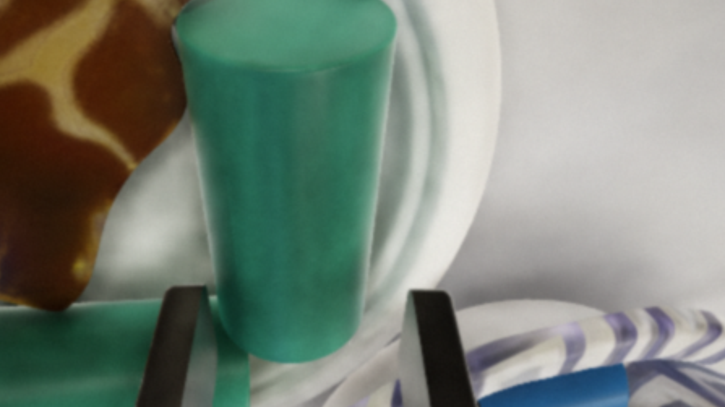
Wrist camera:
Along the gripper's axis, how far is the point at [156, 86] ahead of the jaws?
1 centimeter.
Is the point at [156, 86] located on the left relative to the gripper in this image?
Yes.
Test item: indicate whether the point at [88, 31] is located left or right of the gripper.
Left.
